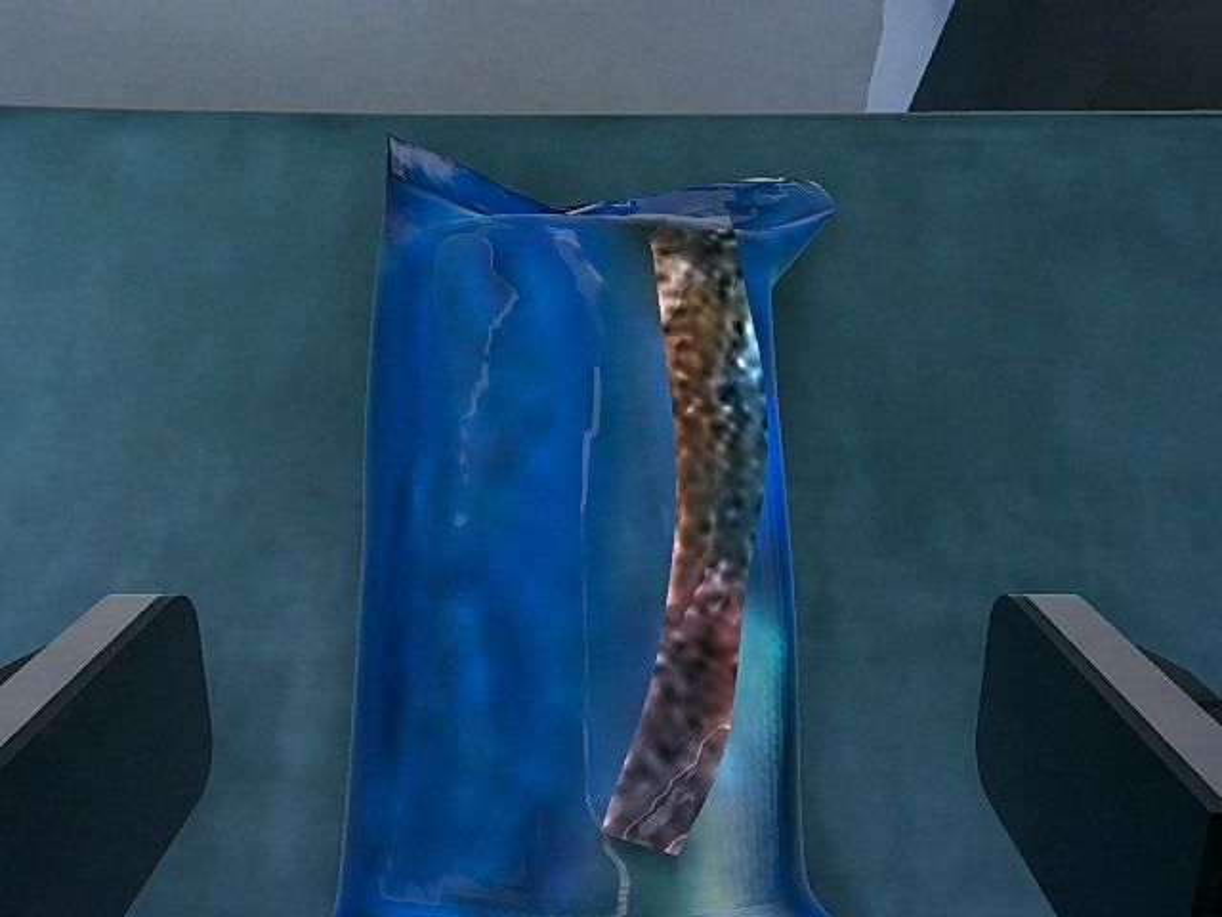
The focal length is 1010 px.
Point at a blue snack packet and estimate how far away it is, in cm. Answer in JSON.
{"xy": [629, 614], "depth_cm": 10.2}
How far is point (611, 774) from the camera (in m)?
0.095
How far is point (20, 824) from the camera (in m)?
0.071
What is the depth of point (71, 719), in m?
0.078
